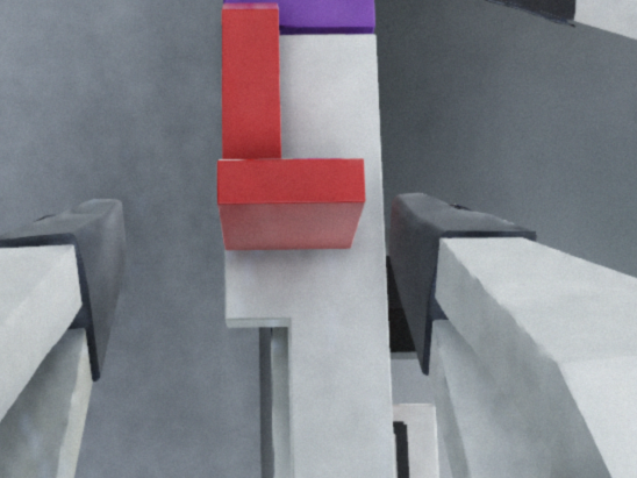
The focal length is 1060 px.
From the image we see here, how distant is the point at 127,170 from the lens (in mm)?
300

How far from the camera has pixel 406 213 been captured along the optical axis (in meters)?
0.15

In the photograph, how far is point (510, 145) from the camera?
39.6 cm

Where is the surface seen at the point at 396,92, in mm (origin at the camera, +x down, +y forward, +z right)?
(-52, 377, 28)

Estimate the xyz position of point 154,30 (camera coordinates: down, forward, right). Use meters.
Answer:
(-0.062, 0.315, -0.049)

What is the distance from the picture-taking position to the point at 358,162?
0.16 metres

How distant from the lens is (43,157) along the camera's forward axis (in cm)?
29.0

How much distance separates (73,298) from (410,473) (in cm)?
14.0

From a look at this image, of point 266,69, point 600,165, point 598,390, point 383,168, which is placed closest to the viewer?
point 598,390

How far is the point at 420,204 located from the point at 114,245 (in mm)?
45

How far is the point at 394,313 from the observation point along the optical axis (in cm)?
22.8

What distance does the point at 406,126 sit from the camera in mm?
375

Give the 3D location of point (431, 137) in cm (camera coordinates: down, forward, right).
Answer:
(-3.6, 37.9, 4.0)

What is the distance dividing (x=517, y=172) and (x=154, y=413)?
0.17 m

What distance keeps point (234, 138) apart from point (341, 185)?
2.9 centimetres

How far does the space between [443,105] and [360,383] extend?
0.726ft

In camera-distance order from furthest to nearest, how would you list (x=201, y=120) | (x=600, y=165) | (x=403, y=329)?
(x=600, y=165)
(x=201, y=120)
(x=403, y=329)

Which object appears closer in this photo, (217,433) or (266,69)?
(266,69)

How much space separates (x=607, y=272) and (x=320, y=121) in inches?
3.24

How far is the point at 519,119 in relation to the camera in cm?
40.1

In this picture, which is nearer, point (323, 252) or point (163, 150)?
point (323, 252)

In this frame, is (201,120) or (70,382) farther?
(201,120)

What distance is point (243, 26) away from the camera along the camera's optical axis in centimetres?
18.4
